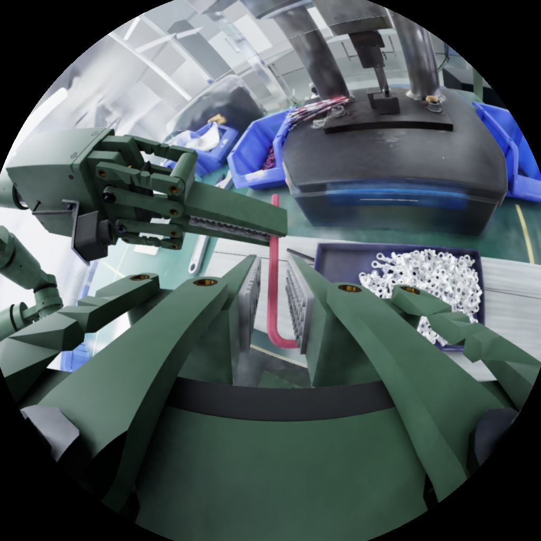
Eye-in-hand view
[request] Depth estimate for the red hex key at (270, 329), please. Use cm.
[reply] Roughly 11.4 centimeters from the viewpoint.
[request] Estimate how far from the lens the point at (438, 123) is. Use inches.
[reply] Roughly 5.3 inches from the viewpoint.
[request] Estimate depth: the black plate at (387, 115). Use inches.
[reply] About 7.1 inches.
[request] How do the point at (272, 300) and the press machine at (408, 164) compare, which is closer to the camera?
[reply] Closer: the point at (272, 300)
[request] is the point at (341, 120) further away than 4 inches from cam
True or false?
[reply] True.
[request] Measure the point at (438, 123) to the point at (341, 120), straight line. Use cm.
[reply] Estimated: 14.2 centimeters.
